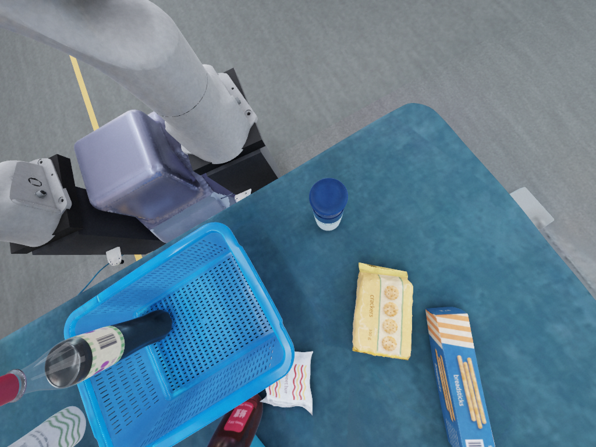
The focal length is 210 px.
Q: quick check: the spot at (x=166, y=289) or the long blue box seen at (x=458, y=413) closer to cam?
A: The long blue box seen at (x=458, y=413) sits closer.
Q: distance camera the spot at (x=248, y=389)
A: Somewhere near 30.7 centimeters.
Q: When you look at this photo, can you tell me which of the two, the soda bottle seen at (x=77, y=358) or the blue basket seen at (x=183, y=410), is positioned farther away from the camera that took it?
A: the blue basket
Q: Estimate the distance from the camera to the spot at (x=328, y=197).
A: About 25.9 centimeters from the camera.
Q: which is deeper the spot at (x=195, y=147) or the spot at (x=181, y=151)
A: The spot at (x=181, y=151).
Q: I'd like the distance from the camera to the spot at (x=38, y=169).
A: It's roughly 50.9 centimeters from the lens.
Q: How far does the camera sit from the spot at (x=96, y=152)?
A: Approximately 50.6 centimeters.
